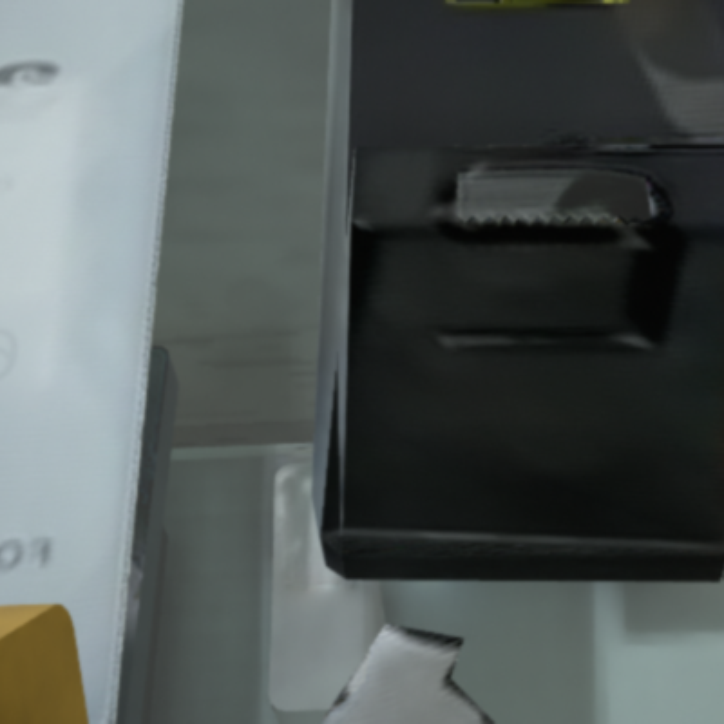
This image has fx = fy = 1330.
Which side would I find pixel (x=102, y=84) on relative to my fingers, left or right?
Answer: Left
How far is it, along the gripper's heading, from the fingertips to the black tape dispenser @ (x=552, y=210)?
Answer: About 43 millimeters
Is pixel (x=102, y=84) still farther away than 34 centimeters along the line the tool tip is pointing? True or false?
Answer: False
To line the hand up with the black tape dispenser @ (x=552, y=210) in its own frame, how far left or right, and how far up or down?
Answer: 2 millimeters right and 21 millimeters up
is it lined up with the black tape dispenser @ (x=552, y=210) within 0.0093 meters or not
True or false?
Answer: False
